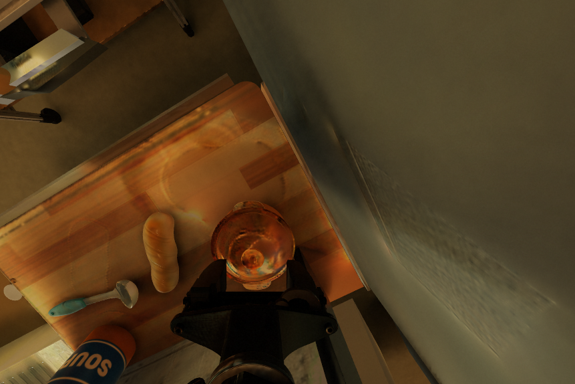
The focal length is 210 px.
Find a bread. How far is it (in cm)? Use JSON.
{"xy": [158, 249], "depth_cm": 23.7}
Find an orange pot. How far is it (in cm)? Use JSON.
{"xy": [244, 204], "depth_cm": 21.5}
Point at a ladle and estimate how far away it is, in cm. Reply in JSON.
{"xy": [121, 290], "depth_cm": 27.1}
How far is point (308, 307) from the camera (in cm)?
14.2
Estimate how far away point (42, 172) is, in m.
0.788
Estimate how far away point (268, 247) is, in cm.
21.0
